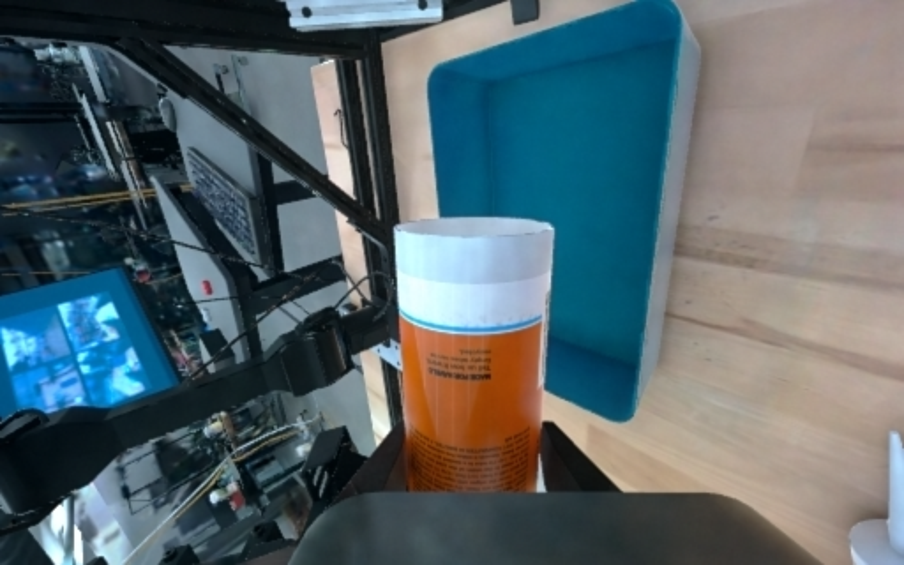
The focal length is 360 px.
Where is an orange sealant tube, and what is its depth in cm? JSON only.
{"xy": [444, 286], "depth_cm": 9.3}
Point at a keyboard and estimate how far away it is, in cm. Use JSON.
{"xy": [219, 196], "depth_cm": 84.9}
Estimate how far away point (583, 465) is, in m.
0.109
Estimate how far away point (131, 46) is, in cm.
27.2
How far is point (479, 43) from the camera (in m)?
0.319
